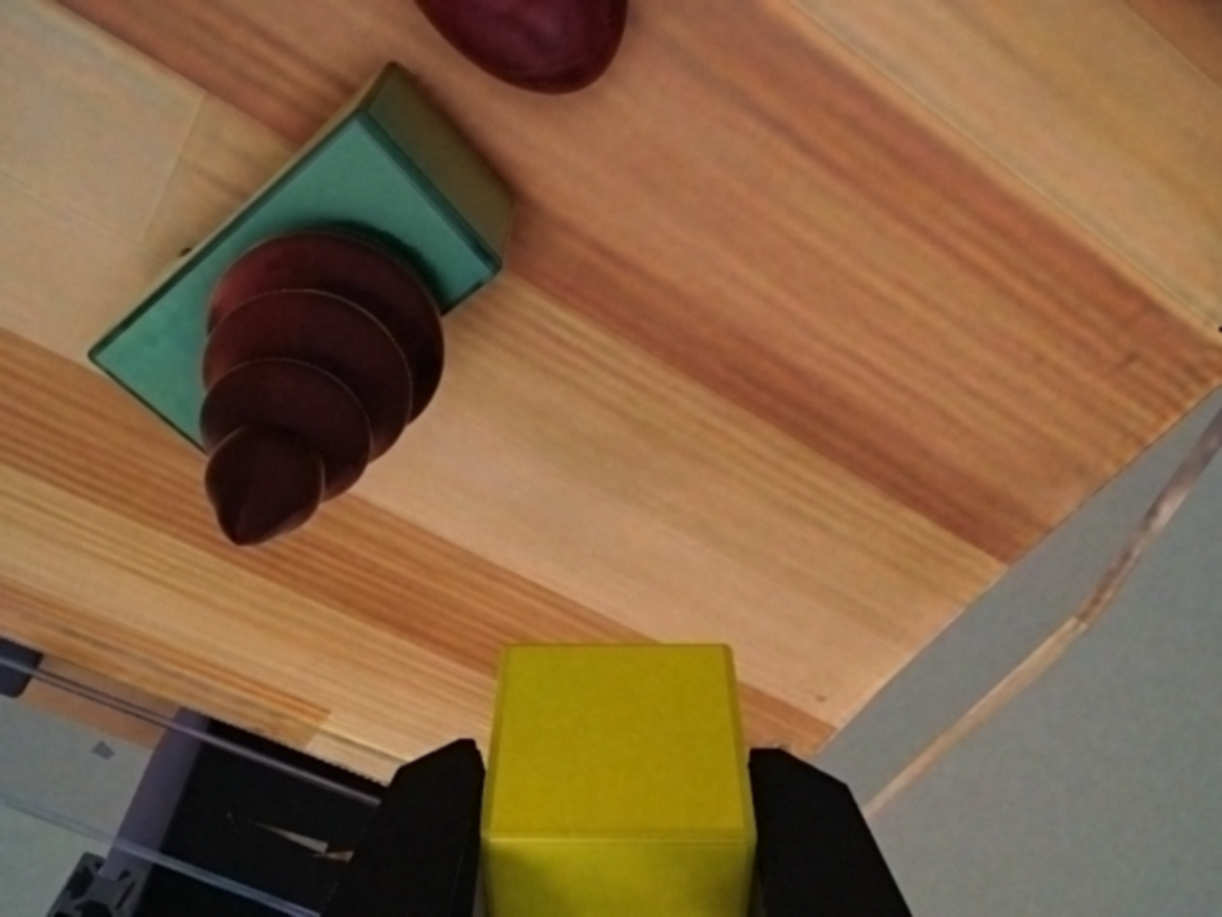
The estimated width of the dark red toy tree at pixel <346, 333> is 3.8 centimeters.
